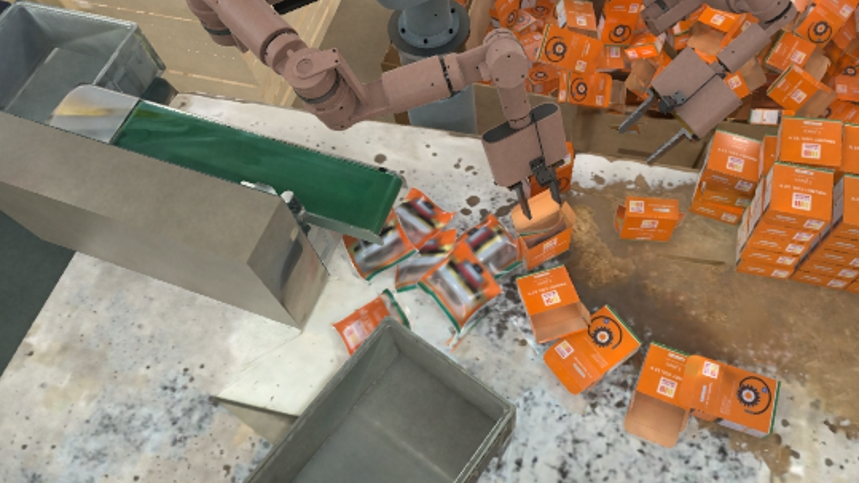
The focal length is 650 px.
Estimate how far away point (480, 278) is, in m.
1.36
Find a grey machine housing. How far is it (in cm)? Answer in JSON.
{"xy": [223, 192], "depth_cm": 112.4}
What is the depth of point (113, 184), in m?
1.14
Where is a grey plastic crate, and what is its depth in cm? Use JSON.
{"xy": [364, 480], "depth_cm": 122.6}
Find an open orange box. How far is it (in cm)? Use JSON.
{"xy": [658, 388], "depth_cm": 123.6}
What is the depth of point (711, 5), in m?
1.30
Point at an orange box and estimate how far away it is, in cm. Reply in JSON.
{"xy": [544, 302], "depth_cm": 129.3}
